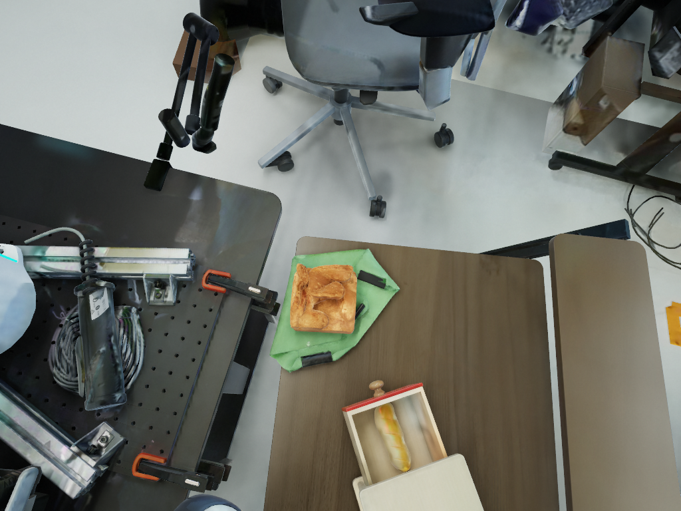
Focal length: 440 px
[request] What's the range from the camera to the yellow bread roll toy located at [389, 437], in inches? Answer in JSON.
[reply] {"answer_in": 25.8}
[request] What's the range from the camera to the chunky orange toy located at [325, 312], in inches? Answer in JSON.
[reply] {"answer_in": 27.6}
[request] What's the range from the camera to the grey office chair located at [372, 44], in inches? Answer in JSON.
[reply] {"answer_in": 45.7}
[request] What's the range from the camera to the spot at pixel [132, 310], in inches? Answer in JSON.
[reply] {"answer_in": 25.6}
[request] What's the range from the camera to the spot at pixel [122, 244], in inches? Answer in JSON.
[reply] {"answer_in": 27.5}
